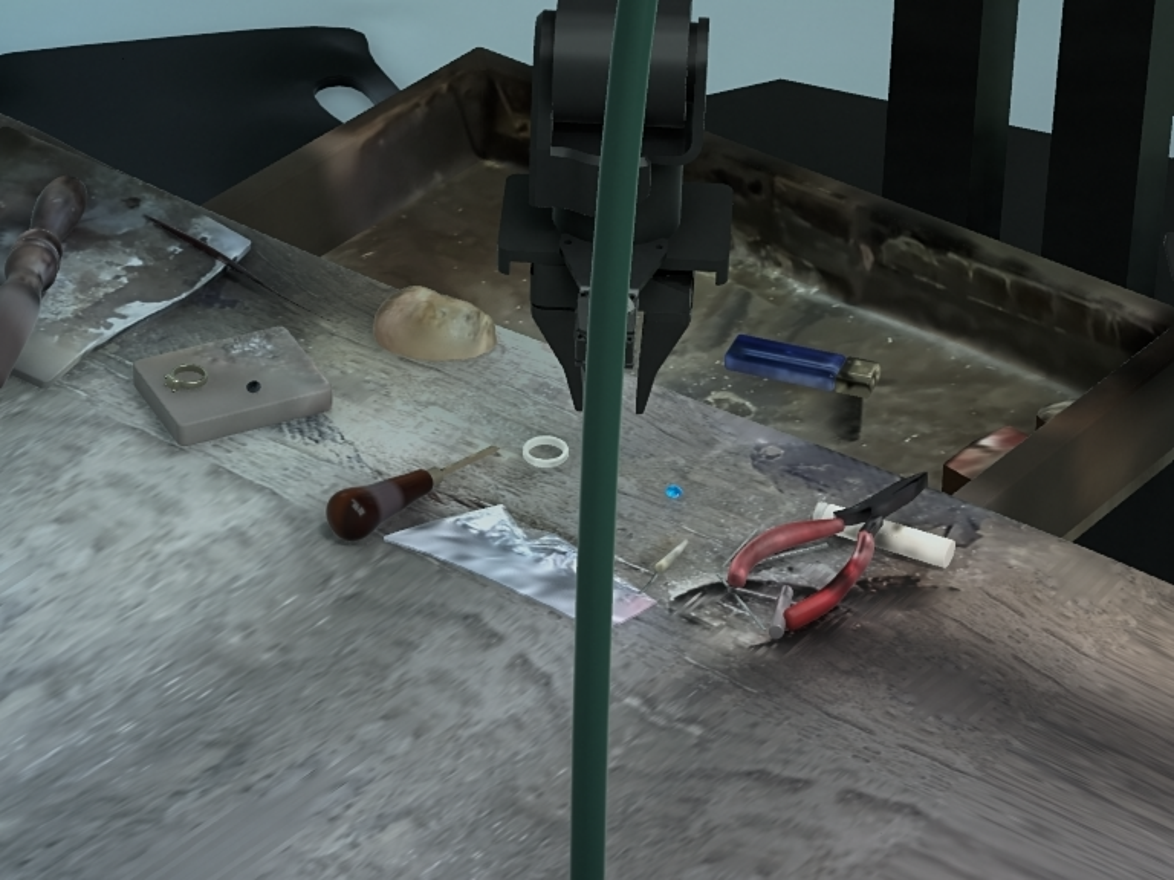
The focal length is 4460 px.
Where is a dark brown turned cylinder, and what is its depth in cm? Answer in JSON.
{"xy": [42, 260], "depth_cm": 216.1}
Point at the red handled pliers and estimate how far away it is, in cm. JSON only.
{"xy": [795, 535], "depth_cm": 200.9}
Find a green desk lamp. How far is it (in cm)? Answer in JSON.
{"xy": [630, 89], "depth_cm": 133.8}
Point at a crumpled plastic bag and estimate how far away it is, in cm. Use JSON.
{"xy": [480, 532], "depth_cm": 202.1}
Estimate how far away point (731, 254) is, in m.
2.42
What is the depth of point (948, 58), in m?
2.44
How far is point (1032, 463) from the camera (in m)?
2.15
